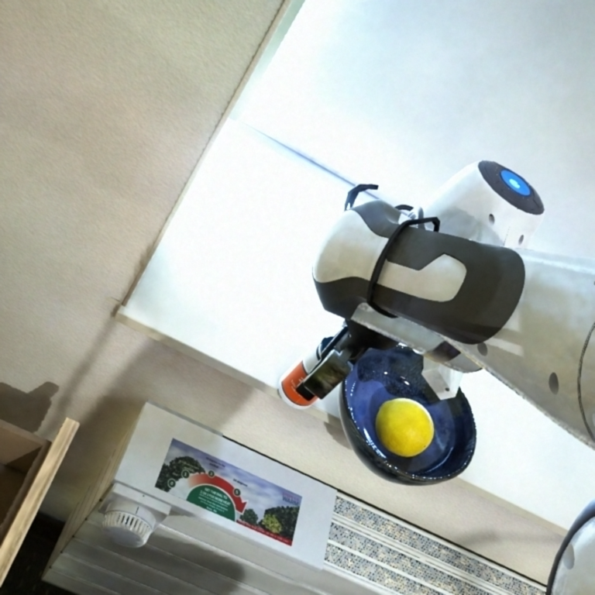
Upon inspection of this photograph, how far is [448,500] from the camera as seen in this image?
3.462 feet

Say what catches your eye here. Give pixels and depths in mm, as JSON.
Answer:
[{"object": "yellow lemon", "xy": [413, 430], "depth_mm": 896}]

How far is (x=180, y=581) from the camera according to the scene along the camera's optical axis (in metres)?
1.13

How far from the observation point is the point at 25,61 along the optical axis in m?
0.68

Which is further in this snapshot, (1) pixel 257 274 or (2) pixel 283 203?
(2) pixel 283 203

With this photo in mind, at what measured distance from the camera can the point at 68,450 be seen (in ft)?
3.85

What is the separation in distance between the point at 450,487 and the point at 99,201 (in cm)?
60.3

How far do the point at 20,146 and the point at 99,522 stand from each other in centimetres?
54.5

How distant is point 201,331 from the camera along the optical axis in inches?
36.17

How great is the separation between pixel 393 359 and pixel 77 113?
0.50 m

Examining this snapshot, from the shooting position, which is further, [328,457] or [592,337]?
[328,457]

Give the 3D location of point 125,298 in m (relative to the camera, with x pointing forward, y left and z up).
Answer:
(0.876, 0.200, -0.001)

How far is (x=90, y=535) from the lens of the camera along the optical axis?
107.9cm

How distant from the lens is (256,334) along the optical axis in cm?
95.7

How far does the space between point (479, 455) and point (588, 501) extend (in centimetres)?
18.8

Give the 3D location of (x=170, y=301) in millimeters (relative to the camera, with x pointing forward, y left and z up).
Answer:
(923, 155, -5)

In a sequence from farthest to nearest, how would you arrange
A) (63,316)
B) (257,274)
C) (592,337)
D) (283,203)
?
(283,203) > (257,274) > (63,316) > (592,337)

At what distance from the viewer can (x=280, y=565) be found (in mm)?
1026
